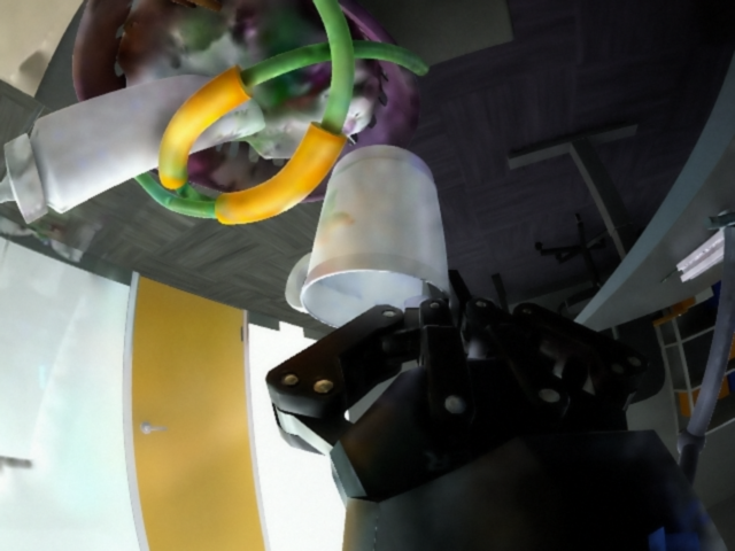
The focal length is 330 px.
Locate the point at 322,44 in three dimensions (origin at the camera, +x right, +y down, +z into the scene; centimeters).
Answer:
(-1.9, -9.5, 11.1)

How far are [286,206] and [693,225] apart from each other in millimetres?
358

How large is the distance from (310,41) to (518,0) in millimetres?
819

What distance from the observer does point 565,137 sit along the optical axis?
105.3cm

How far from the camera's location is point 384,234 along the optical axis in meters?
0.134

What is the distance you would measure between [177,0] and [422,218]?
0.161m

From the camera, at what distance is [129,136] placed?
0.116m

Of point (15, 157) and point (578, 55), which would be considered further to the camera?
point (578, 55)

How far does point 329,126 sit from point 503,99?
103.5cm

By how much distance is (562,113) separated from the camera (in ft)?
3.070

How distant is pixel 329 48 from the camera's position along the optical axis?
11.1 cm

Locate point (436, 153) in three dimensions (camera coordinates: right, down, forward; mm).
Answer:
(253, -445, 1123)

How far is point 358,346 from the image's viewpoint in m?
0.105

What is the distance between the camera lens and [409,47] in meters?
0.221

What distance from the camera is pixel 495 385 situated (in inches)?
3.37

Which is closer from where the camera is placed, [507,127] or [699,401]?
[699,401]

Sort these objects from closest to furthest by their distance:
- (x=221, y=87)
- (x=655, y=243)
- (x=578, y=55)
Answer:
(x=221, y=87) < (x=655, y=243) < (x=578, y=55)
